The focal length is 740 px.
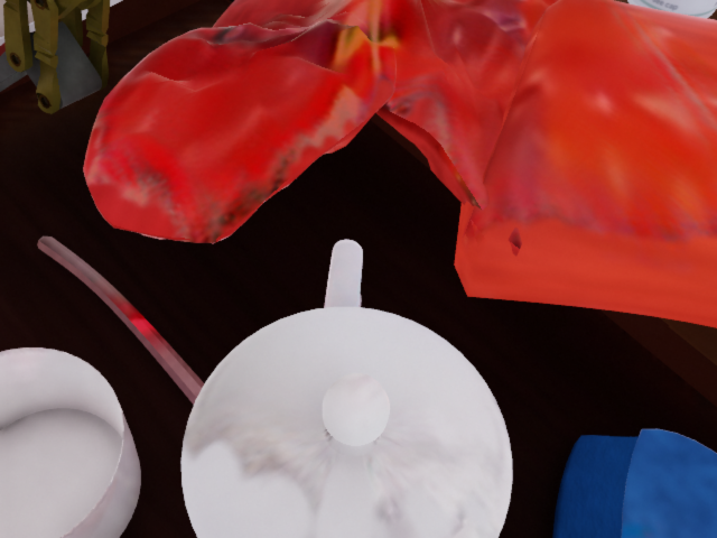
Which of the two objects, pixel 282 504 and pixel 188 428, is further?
pixel 188 428

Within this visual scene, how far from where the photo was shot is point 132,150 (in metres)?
0.281

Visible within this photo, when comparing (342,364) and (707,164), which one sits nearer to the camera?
(342,364)

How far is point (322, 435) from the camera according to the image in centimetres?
19.3

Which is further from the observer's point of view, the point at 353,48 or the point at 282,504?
the point at 353,48

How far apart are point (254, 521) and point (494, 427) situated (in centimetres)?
7.3

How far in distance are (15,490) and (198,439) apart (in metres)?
0.129

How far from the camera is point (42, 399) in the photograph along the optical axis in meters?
0.299

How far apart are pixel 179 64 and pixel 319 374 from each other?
0.176 m

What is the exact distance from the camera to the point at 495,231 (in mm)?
266

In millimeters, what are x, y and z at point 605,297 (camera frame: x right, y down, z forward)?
(91, 11, 273)

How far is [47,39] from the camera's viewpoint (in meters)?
0.292

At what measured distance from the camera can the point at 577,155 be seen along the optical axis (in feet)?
0.922

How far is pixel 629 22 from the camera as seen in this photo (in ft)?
1.079

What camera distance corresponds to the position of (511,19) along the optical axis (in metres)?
0.336

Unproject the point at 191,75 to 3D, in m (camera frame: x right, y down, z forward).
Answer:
(-0.071, -0.082, 0.313)

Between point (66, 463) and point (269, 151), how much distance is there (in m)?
0.148
